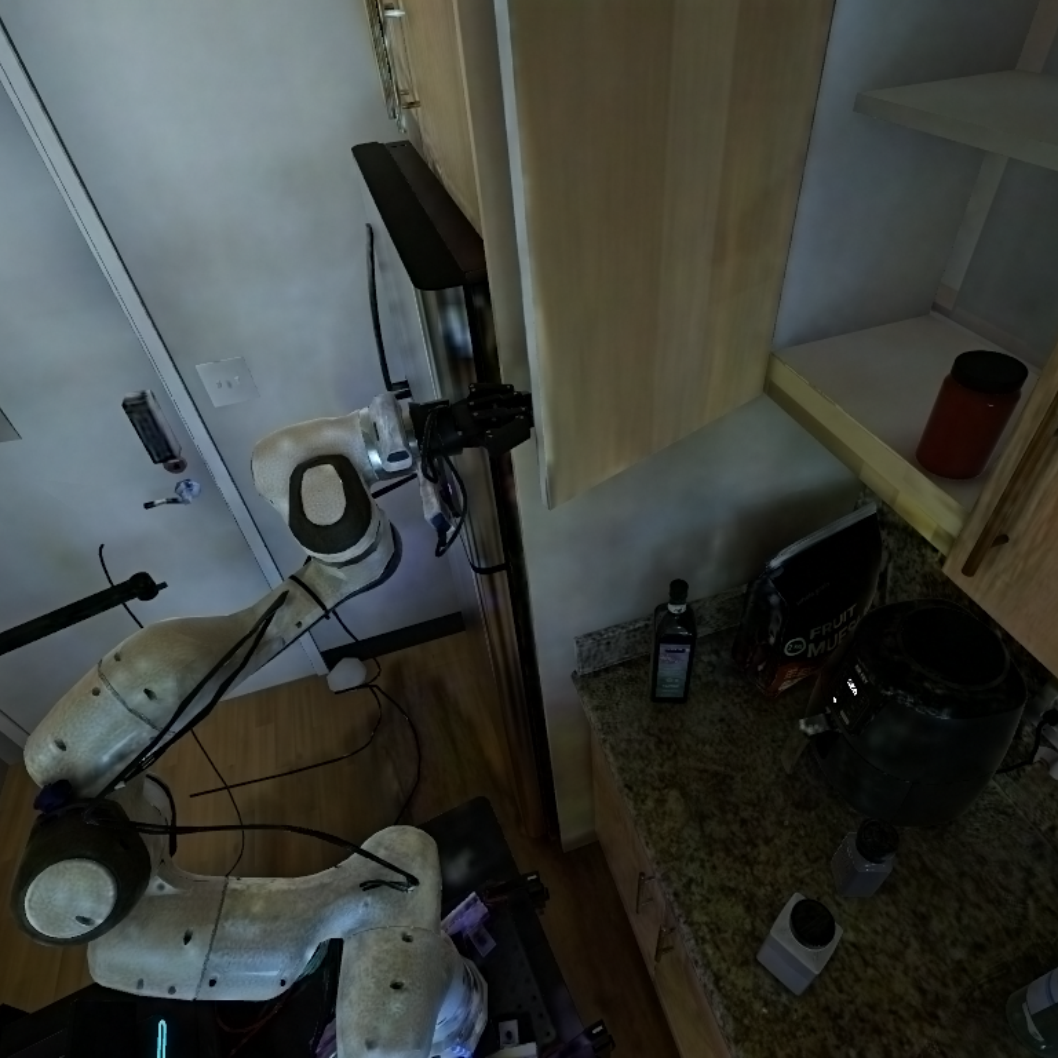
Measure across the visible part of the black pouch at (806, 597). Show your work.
Physical span: about 40.0 cm
Edge pixels: (744, 675), (876, 511)
Apparent span = sqrt((876 - 744)^2 + (675 - 511)^2) = 211 px
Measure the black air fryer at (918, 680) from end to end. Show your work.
Physical span: about 31.8 cm
Edge pixels: (879, 606), (980, 794)
Apparent span = sqrt((980 - 879)^2 + (794 - 606)^2) = 213 px
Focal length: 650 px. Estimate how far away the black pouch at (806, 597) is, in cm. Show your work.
Distance from the camera = focal length * physical span / apparent span = 650 * 40.0 / 211 = 123.2 cm
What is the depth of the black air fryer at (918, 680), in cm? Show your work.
Distance from the camera = focal length * physical span / apparent span = 650 * 31.8 / 213 = 97.0 cm
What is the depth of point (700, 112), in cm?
64.4
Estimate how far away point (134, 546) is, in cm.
189.6
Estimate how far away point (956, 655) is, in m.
0.931
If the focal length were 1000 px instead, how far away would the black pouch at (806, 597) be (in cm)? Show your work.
Distance from the camera = focal length * physical span / apparent span = 1000 * 40.0 / 211 = 189.6 cm
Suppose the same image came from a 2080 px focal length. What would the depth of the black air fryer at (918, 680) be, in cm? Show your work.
Distance from the camera = focal length * physical span / apparent span = 2080 * 31.8 / 213 = 310.5 cm
